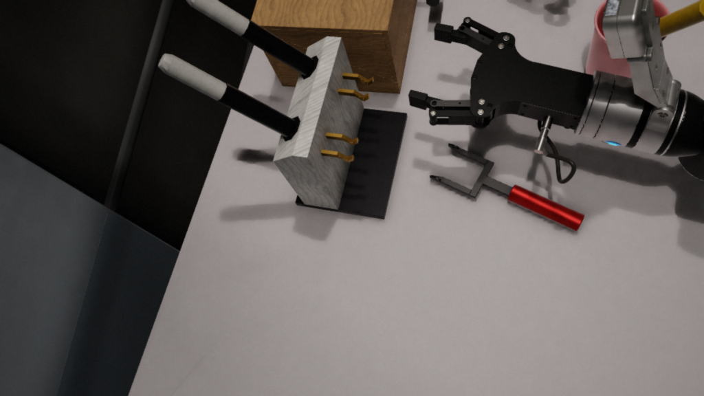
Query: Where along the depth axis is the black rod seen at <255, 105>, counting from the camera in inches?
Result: 18.7 inches.
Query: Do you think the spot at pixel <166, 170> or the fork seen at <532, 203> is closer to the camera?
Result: The fork seen at <532, 203>.
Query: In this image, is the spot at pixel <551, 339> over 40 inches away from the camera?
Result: No.
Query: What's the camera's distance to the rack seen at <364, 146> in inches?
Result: 24.4 inches.
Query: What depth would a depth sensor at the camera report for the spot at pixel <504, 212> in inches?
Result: 22.5 inches.
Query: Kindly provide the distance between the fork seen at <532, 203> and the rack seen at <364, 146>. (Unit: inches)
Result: 7.4 inches.
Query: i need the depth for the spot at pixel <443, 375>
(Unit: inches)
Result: 20.6 inches.
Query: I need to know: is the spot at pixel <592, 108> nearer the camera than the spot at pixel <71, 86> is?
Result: Yes.
